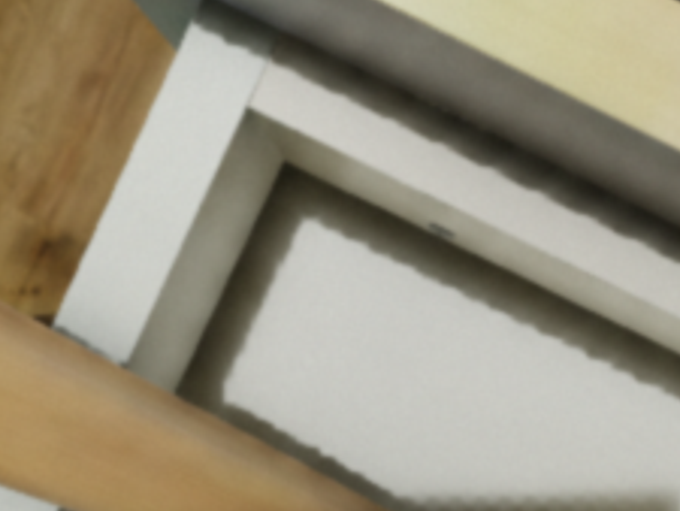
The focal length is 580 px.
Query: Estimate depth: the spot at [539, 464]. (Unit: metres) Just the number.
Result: 0.161
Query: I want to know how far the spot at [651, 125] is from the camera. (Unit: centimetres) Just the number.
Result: 8.0
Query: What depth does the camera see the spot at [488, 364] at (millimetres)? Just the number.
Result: 162
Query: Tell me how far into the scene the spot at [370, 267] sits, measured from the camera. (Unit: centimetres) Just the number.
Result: 16.5
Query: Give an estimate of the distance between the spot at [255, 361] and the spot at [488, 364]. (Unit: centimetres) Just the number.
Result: 6.6
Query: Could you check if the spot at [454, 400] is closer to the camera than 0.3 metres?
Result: yes
